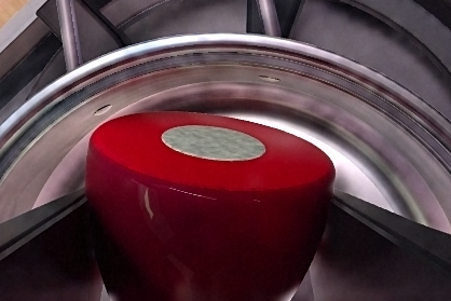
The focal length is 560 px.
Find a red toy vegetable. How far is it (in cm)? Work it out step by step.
Pixel: (238, 242)
Edge pixels: (88, 206), (328, 206)
Size in the image = 328 - 88 = 240 px
Real size: about 3.5 cm
Distance = focal length * real size / size in the image = 560 * 3.5 / 240 = 8.2 cm
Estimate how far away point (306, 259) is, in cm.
8.4
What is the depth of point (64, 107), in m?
0.091
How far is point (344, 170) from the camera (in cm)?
11.0
